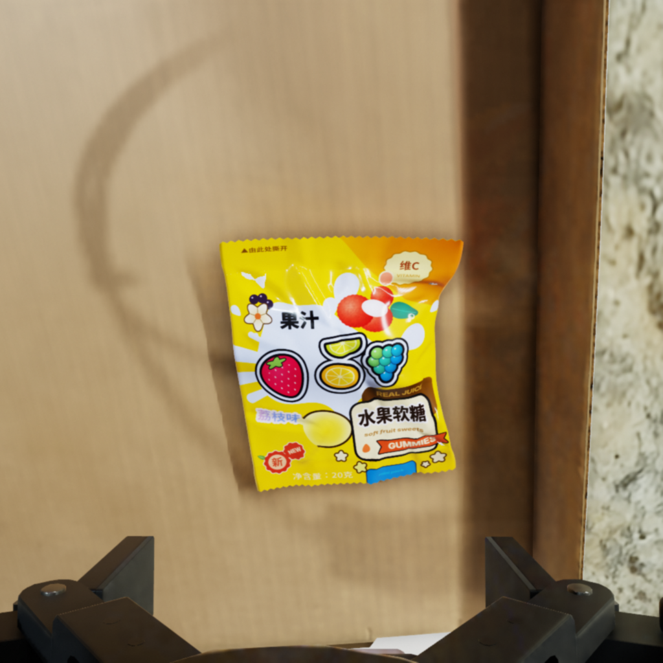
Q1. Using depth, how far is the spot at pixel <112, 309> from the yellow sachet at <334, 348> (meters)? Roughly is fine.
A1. Approximately 0.09 m

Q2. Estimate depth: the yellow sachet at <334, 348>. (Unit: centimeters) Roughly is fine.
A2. Approximately 23 cm

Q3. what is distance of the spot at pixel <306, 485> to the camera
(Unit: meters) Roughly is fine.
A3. Approximately 0.27 m

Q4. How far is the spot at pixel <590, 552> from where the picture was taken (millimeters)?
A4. Approximately 284 mm

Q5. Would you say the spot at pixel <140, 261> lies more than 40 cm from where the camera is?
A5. No

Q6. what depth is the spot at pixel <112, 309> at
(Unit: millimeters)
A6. Approximately 247 mm

